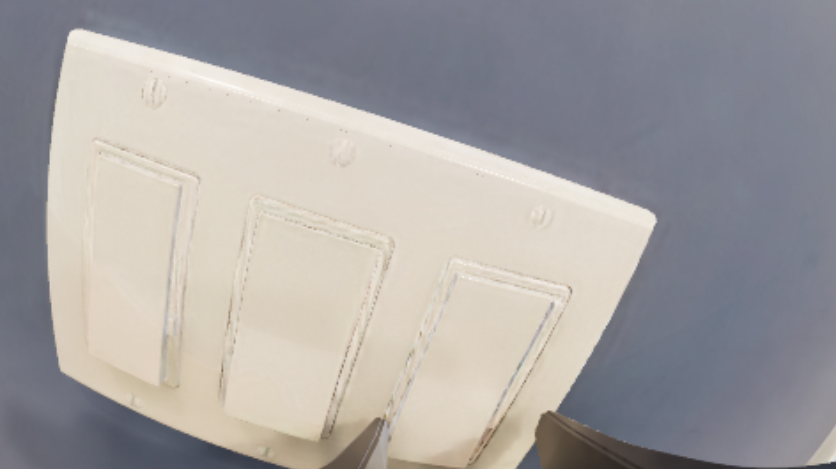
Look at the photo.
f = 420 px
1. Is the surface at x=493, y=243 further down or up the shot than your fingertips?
up
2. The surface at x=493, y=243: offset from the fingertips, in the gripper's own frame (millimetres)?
right by 5, up by 50, forward by 16
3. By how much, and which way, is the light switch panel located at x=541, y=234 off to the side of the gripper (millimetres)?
right by 16
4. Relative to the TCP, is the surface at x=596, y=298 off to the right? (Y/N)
Y
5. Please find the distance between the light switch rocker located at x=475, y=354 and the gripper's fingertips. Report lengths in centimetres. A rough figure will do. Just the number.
2
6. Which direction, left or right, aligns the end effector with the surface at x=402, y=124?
left
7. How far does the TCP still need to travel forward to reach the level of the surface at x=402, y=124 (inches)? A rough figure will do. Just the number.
1
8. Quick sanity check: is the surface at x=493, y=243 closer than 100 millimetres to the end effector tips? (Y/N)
Y
